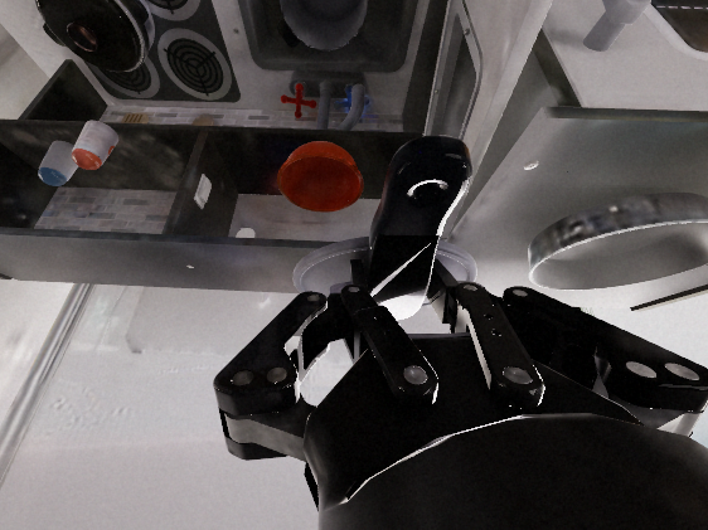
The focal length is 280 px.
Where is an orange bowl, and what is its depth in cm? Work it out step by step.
Position in the image: (339, 181)
Edge pixels: (293, 151), (348, 206)
Size in the image = sqrt((348 - 293)**2 + (206 - 151)**2) = 78 px
Physical size ~ 10.5 cm
Depth = focal length * physical size / size in the image = 280 * 10.5 / 78 = 37.7 cm
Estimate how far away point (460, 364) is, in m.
0.084
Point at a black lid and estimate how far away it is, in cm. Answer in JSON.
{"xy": [115, 32], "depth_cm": 37.7}
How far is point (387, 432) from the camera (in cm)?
6.5
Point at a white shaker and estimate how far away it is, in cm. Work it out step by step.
Position in the image: (56, 164)
Edge pixels: (49, 184), (70, 143)
Size in the image = sqrt((70 - 49)**2 + (184 - 143)**2) = 46 px
Physical size ~ 6.2 cm
Depth = focal length * physical size / size in the image = 280 * 6.2 / 46 = 37.7 cm
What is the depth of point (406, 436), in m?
0.064
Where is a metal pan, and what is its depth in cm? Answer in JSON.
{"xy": [694, 238], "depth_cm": 21.1}
